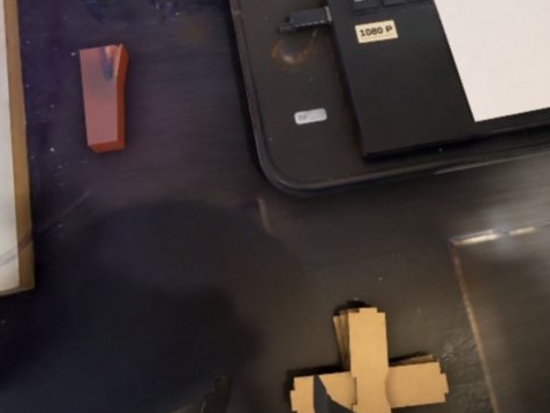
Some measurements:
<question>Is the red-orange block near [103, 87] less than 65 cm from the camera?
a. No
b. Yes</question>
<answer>b. Yes</answer>
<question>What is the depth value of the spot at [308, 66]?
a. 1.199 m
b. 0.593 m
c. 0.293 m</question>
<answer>c. 0.293 m</answer>
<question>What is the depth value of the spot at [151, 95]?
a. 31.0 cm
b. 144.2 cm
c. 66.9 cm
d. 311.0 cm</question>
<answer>a. 31.0 cm</answer>
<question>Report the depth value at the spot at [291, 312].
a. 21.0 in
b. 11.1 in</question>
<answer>b. 11.1 in</answer>
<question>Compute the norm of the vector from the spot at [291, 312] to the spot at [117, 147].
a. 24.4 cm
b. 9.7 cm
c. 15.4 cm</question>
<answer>c. 15.4 cm</answer>
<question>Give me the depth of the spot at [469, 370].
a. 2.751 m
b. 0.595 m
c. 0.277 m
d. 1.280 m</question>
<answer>c. 0.277 m</answer>
